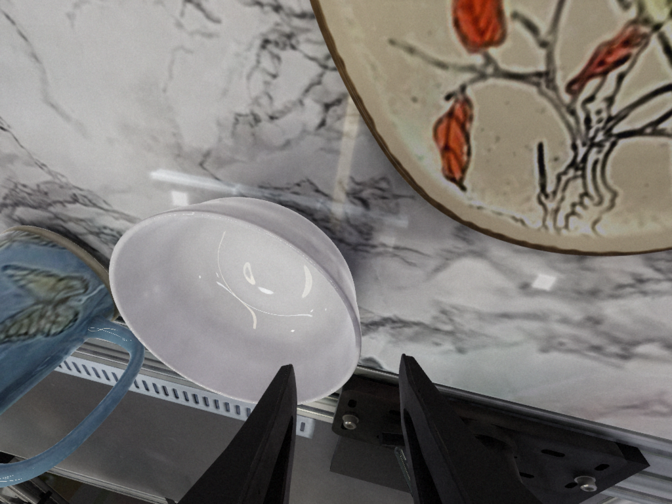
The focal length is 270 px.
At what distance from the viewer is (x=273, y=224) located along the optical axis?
91 millimetres

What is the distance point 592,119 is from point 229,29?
13.7 cm

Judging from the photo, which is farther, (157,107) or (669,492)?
(669,492)

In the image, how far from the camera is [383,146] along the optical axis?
91 millimetres

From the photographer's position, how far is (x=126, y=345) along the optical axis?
0.598 ft

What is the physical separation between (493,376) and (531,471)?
10.4 cm

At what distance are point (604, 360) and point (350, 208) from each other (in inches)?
6.82

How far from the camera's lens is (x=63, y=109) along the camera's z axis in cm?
13.3

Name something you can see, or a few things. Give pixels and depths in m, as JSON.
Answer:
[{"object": "white bowl", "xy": [262, 258], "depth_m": 0.148}]

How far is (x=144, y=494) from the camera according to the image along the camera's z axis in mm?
490

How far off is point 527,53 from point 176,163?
0.505 feet

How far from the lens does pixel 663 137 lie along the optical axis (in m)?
0.091

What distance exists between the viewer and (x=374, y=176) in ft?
0.407

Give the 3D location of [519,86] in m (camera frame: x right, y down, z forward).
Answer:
(0.062, -0.056, 0.091)

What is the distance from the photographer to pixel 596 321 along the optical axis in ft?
0.472

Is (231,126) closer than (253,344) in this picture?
Yes

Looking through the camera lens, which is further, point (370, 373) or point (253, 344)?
point (370, 373)

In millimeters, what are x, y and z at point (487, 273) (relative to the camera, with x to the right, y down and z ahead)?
(79, 11, 140)
